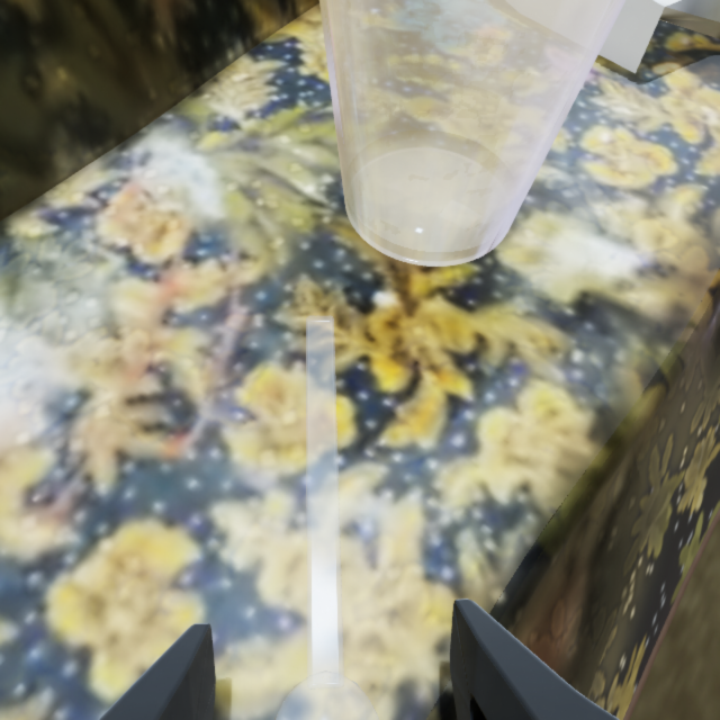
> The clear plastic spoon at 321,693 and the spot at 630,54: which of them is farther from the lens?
the spot at 630,54
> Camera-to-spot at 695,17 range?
roughly 8.9in
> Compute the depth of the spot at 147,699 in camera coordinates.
roughly 3.1in
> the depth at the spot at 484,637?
roughly 3.5in
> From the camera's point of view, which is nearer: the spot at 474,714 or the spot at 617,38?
the spot at 474,714
